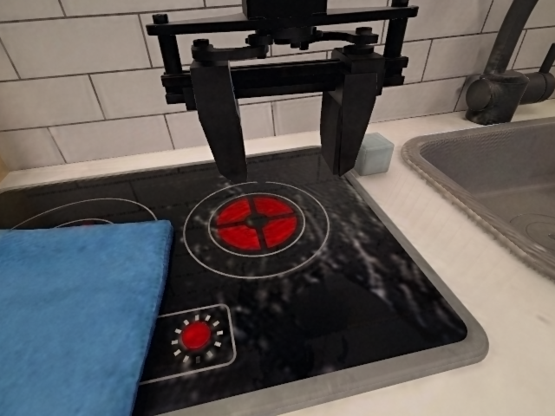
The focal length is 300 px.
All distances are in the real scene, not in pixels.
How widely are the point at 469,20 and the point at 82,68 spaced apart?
33.3 centimetres

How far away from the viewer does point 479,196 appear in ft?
1.04

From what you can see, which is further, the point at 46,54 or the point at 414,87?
the point at 414,87

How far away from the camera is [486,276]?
0.514 ft

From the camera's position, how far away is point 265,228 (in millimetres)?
182

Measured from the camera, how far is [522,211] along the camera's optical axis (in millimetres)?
298

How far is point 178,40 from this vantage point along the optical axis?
230mm

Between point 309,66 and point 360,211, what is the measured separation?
0.10 m

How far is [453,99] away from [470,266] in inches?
9.10

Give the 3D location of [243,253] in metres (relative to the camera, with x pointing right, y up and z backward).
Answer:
(-0.020, -0.026, -0.166)

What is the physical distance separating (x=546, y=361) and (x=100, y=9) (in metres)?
0.32

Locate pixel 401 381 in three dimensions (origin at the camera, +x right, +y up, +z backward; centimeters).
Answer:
(4.7, -6.6, -11.6)

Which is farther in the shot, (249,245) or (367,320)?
(249,245)

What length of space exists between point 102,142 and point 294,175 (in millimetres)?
177

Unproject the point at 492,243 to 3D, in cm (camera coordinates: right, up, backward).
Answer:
(12.1, -2.0, -17.5)

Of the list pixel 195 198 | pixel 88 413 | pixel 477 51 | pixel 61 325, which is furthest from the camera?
pixel 477 51

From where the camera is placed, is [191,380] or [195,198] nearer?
[191,380]

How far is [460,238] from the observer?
179 millimetres

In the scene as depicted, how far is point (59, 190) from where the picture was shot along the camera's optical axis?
22.2cm

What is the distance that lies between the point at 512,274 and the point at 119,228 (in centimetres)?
21.5

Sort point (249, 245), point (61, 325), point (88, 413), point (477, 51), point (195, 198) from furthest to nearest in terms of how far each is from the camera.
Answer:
point (477, 51)
point (195, 198)
point (249, 245)
point (61, 325)
point (88, 413)

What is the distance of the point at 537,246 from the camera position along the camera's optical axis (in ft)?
0.55

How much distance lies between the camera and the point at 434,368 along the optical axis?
0.12 meters
